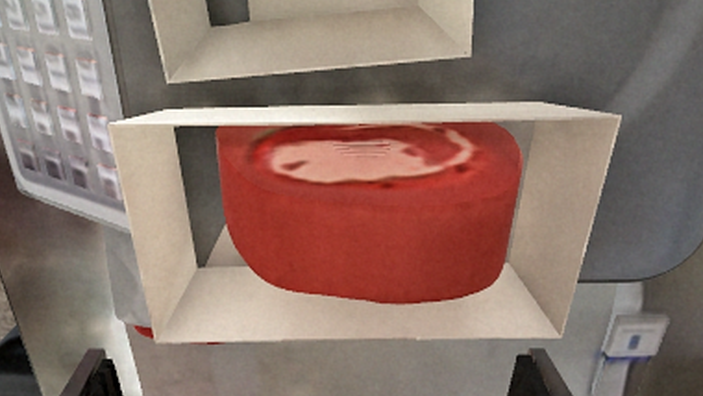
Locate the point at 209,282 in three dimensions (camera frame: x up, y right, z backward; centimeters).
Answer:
(-3.4, -5.7, -20.3)

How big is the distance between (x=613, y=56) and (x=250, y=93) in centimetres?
12.5

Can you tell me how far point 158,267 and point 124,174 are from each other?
4.0 centimetres

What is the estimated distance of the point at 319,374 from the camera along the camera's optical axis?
38.8cm

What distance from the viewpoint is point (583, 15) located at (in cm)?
17.8

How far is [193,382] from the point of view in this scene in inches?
15.19

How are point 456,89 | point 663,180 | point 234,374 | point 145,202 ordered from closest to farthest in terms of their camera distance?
point 145,202
point 456,89
point 663,180
point 234,374

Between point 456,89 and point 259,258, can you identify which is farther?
point 456,89

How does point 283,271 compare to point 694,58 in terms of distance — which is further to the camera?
point 694,58

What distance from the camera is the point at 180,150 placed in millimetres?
184

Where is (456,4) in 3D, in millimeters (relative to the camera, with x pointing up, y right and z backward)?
(52, 28, -143)

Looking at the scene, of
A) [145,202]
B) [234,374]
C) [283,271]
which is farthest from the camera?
[234,374]

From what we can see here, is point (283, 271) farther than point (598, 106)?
No

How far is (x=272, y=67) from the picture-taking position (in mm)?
141

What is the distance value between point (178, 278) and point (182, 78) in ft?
0.28

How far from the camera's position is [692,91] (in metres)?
0.19

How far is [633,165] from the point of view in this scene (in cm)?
20.5

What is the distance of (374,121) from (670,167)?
0.13 meters

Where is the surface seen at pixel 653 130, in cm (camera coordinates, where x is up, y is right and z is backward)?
(2.4, 10.9, -19.8)

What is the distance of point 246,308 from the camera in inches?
7.63

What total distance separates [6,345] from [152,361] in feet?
2.42

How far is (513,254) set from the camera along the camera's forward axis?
21.2 cm

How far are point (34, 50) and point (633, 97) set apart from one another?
235mm
